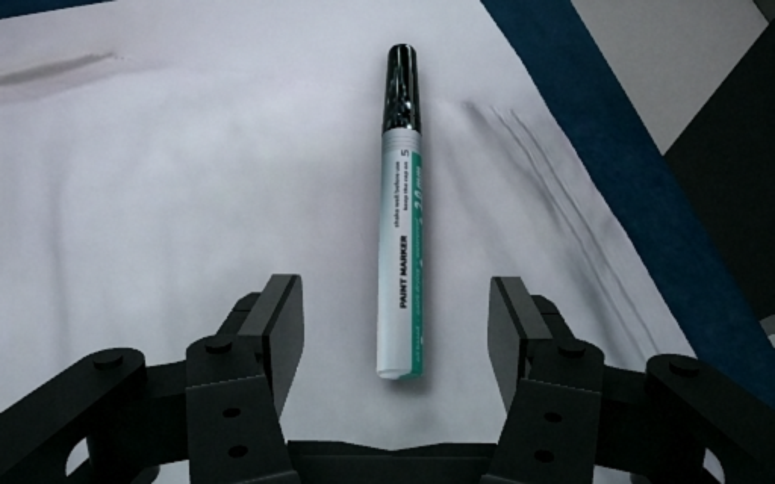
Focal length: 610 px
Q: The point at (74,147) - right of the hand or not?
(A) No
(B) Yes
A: A
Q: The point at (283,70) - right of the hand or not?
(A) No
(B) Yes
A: A
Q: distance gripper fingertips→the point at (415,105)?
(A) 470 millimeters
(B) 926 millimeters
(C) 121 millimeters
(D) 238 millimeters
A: C
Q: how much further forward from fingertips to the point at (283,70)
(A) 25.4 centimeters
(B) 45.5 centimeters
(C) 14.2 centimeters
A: C
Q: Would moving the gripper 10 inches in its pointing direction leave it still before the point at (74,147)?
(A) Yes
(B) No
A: B
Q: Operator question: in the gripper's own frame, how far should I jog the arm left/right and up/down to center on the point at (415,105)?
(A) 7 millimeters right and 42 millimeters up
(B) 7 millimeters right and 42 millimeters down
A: A
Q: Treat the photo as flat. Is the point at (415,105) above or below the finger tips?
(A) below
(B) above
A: B
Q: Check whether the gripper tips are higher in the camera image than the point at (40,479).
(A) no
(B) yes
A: B
